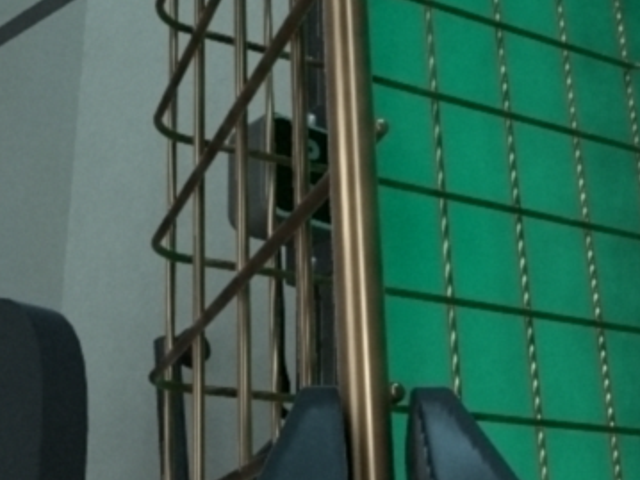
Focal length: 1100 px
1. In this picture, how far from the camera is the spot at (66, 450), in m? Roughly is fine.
1.04
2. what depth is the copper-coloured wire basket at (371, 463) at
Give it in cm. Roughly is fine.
10
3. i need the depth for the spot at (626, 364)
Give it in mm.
330
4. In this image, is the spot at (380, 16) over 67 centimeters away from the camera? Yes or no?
no
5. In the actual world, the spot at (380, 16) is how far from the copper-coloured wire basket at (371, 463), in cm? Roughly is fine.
36
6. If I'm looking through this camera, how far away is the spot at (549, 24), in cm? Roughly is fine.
38
